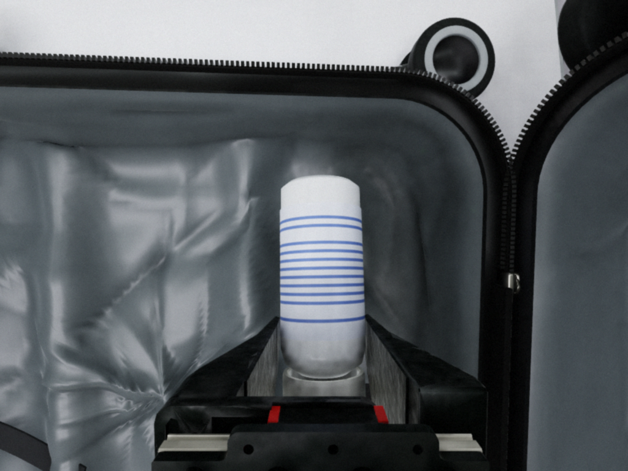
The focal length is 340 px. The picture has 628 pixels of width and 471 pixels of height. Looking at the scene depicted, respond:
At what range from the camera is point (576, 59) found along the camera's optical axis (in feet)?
0.58

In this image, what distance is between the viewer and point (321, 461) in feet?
0.27

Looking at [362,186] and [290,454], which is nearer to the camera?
[290,454]

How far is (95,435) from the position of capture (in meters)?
0.24

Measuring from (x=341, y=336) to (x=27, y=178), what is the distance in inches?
9.54

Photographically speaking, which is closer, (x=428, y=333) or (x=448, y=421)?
(x=448, y=421)

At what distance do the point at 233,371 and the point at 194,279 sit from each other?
151 mm

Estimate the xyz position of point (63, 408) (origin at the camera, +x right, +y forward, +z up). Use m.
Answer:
(-0.165, 0.226, -0.114)

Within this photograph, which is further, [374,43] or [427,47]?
[374,43]

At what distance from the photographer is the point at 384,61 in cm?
27.1

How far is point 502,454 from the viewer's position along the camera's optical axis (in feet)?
0.56

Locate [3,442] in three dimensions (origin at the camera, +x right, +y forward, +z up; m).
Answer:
(-0.217, 0.239, -0.145)

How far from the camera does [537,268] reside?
6.64 inches

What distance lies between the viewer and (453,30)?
0.705 ft

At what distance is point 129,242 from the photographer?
24.5 cm

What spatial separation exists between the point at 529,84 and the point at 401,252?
0.584 feet

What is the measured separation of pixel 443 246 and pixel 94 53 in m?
0.28
